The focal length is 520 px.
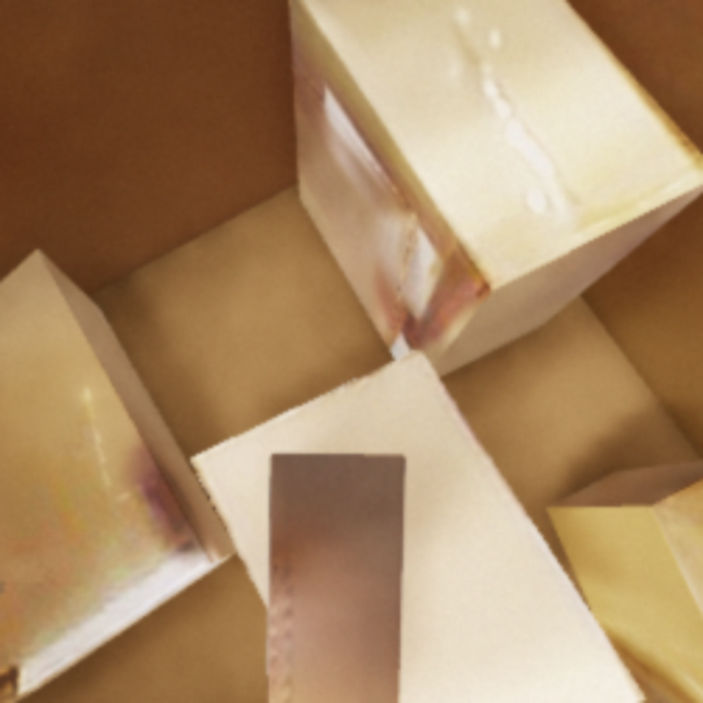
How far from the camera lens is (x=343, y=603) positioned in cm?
16.5

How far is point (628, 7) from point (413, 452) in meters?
0.265

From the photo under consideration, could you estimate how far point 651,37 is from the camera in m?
0.336

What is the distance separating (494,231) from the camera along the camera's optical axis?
271mm

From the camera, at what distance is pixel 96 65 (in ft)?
0.965

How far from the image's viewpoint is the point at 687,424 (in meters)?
0.446

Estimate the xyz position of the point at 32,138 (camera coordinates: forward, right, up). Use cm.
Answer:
(30.2, -19.3, 12.0)

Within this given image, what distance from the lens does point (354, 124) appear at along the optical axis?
0.317 m

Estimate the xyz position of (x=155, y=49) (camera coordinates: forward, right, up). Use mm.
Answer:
(309, -118, 164)

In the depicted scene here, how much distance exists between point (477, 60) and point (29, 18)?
0.219m

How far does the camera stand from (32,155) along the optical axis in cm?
31.0

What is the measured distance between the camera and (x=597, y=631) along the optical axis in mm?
261

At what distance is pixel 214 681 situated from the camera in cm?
36.0

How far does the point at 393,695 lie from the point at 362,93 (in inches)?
10.77

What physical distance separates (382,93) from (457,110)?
0.038 metres

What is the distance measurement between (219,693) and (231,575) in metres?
0.089

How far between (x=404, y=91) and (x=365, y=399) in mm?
155

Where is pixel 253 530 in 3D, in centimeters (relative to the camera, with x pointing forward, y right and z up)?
(26.1, -5.6, -9.9)
